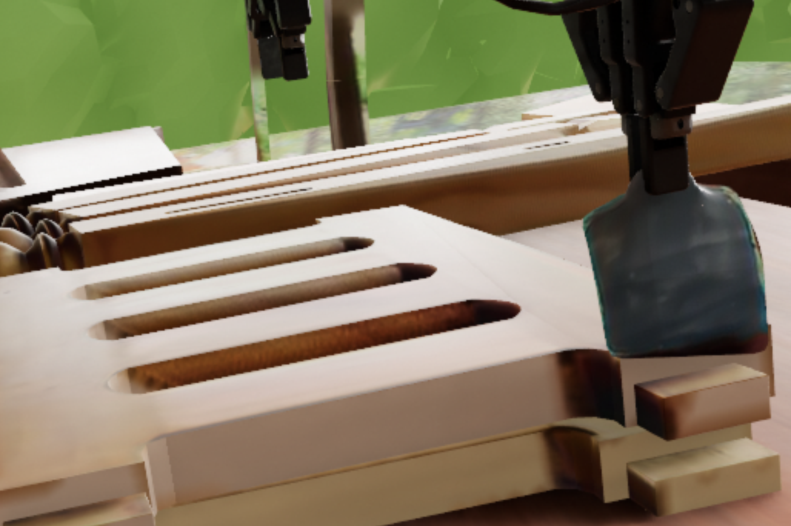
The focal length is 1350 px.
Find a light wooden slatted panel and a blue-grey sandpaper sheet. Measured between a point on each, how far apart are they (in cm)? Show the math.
Light wooden slatted panel: pixel (245, 512), depth ≈ 66.6 cm
Blue-grey sandpaper sheet: pixel (713, 288), depth ≈ 66.3 cm
Difference in the image plane ≈ 25.5 cm
Depth difference = 66.6 - 66.3 = 0.3 cm
Distance = √(difference in the image plane² + depth difference²) = √(25.5² + 0.3²) = 25.5 cm
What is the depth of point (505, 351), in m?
0.709
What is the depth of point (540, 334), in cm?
73.3
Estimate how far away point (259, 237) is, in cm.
119.0
